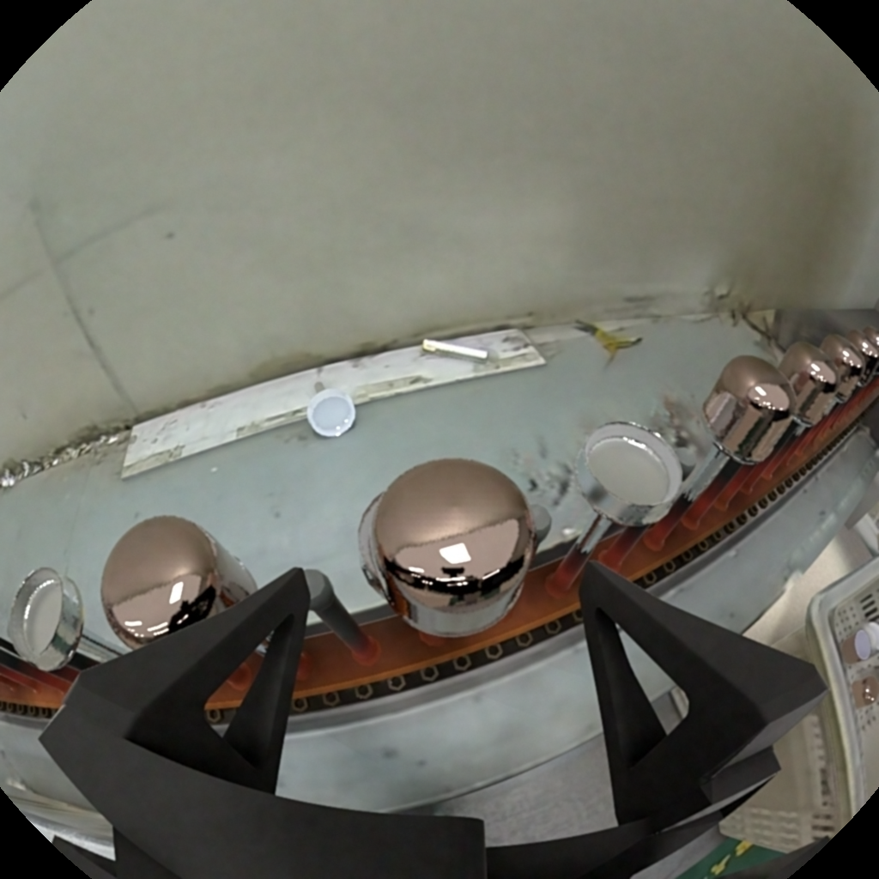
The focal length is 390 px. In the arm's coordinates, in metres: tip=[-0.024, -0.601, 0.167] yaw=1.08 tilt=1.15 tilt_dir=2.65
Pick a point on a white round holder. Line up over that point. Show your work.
White round holder: pixel (326, 415)
Spot straight below the gripper: (444, 672)
Offset right in the image ≈ -0.134 m
Offset up in the image ≈ 0.261 m
Image right, in the arm's axes = (cos(yaw), sin(yaw)) = (cos(1.08), sin(1.08)) = (0.471, 0.882)
Image up, in the arm's axes = (-sin(yaw), cos(yaw)) = (-0.882, 0.471)
Move = offset right * image right + offset up * image up = -0.134 * (0.471, 0.882) + 0.261 * (-0.882, 0.471) = (-0.293, 0.005) m
Goal = tip + move = (-0.024, -0.601) + (-0.293, 0.005) = (-0.317, -0.596) m
Length of the move = sqrt((-0.293)^2 + 0.005^2) = 0.293 m
Lined up before the move (within 0.02 m)? 0.293 >= 0.02, so no
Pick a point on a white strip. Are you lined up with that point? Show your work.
White strip: pixel (358, 382)
Spot straight below the gripper: (444, 672)
Offset right in the image ≈ -0.113 m
Offset up in the image ≈ 0.340 m
Image right, in the arm's axes = (cos(yaw), sin(yaw)) = (cos(1.08), sin(1.08)) = (0.471, 0.882)
Image up, in the arm's axes = (-sin(yaw), cos(yaw)) = (-0.882, 0.471)
Move = offset right * image right + offset up * image up = -0.113 * (0.471, 0.882) + 0.340 * (-0.882, 0.471) = (-0.353, 0.060) m
Goal = tip + move = (-0.024, -0.601) + (-0.353, 0.060) = (-0.377, -0.541) m
Length of the move = sqrt((-0.353)^2 + 0.060^2) = 0.358 m
Lined up (within 0.02 m)? 0.358 >= 0.02, so no
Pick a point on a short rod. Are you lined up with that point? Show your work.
Short rod: pixel (440, 349)
Spot straight below the gripper: (444, 672)
Offset right in the image ≈ -0.007 m
Offset up in the image ≈ 0.394 m
Image right, in the arm's axes = (cos(yaw), sin(yaw)) = (cos(1.08), sin(1.08)) = (0.471, 0.882)
Image up, in the arm's axes = (-sin(yaw), cos(yaw)) = (-0.882, 0.471)
Move = offset right * image right + offset up * image up = -0.007 * (0.471, 0.882) + 0.394 * (-0.882, 0.471) = (-0.351, 0.179) m
Goal = tip + move = (-0.024, -0.601) + (-0.351, 0.179) = (-0.375, -0.422) m
Length of the move = sqrt((-0.351)^2 + 0.179^2) = 0.394 m
Lined up (within 0.02 m)? 0.394 >= 0.02, so no
